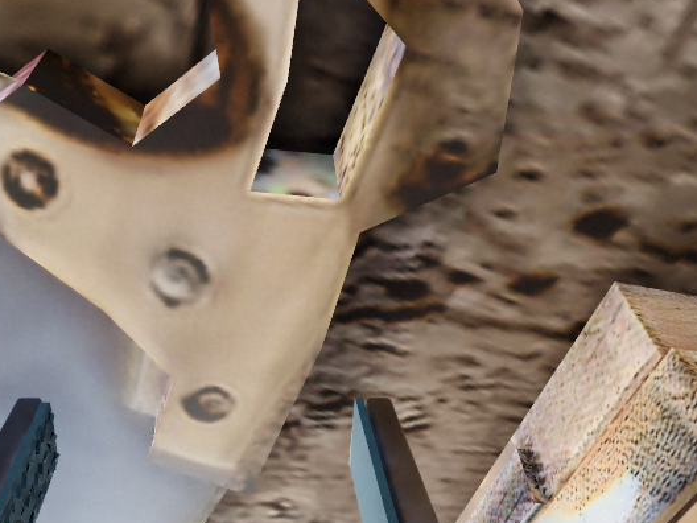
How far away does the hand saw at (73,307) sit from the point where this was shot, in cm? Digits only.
16.4
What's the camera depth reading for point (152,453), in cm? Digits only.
17.9
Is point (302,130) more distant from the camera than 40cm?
no
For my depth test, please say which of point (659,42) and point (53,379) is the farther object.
point (53,379)
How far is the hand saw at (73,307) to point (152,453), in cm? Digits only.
4.5
